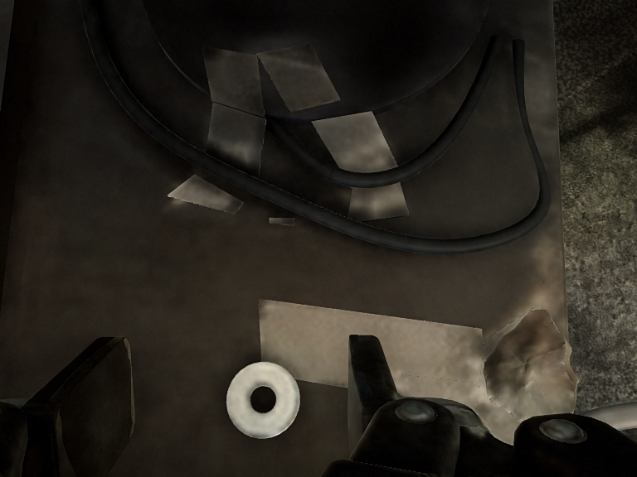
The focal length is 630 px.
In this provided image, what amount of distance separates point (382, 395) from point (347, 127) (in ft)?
0.319

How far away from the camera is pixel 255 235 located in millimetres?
178

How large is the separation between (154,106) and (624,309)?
0.899 m

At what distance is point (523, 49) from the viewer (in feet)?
0.621

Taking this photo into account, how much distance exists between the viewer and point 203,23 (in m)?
0.186

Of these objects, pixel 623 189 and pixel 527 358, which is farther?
pixel 623 189

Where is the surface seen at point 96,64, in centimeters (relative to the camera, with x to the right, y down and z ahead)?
(-6.8, -5.3, 19.1)

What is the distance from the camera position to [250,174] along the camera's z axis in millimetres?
180

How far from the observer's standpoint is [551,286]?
0.172m

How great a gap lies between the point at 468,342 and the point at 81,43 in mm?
146

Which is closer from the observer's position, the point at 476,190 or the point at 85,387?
the point at 85,387

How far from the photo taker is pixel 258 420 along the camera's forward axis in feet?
0.534

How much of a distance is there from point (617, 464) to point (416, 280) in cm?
10.3

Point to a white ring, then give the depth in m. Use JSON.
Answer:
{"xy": [281, 383], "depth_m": 0.165}

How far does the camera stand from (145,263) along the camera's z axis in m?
0.176

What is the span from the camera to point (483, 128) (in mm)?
184

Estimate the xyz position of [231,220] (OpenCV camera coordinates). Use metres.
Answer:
(-0.025, -0.005, 0.179)

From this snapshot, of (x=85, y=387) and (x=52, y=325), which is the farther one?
(x=52, y=325)
